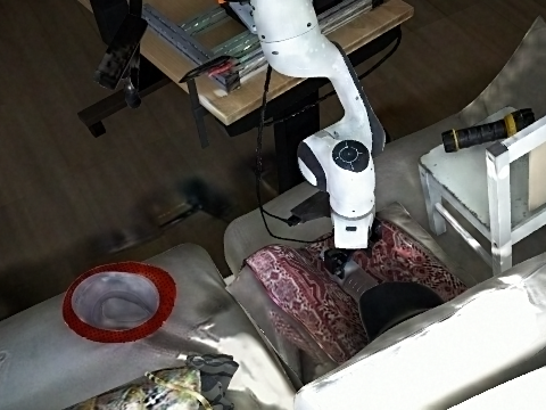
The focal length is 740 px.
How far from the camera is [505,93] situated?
6.399 ft

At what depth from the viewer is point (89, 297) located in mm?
1745

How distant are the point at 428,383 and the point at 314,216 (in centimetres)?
42.9

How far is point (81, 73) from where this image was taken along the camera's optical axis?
10.336 feet

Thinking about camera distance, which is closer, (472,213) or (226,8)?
(472,213)

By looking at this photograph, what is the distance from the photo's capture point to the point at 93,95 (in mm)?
3049

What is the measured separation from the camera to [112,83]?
1.32m

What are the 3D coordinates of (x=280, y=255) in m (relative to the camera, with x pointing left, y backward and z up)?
(-0.016, -1.616, -0.110)

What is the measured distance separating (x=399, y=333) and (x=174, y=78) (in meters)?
0.87

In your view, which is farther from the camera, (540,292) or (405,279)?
(405,279)

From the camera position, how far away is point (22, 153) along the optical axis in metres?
2.86

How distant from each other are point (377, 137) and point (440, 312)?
0.36m

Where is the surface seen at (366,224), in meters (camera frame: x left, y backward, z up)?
(-0.180, -1.414, -0.038)

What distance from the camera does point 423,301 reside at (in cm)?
148.2

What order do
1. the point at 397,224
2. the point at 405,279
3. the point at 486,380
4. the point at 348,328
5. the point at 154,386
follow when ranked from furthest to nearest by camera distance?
the point at 397,224 > the point at 405,279 > the point at 348,328 > the point at 486,380 > the point at 154,386

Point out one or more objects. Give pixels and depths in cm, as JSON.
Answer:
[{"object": "red hat", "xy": [113, 297], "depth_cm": 174.6}]

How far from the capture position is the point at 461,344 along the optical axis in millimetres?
1234

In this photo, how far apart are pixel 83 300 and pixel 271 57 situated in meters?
0.77
